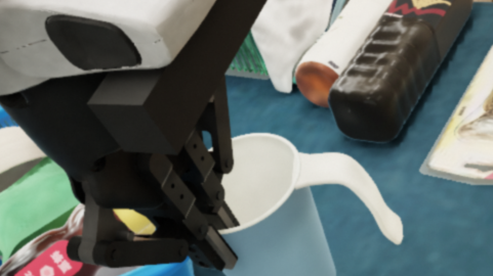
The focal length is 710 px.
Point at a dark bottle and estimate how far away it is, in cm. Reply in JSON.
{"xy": [402, 52], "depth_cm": 66.9}
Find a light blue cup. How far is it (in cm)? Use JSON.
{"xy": [269, 200], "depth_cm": 47.1}
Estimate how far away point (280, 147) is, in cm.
43.1
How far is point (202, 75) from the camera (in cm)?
25.3
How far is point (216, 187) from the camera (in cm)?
37.8
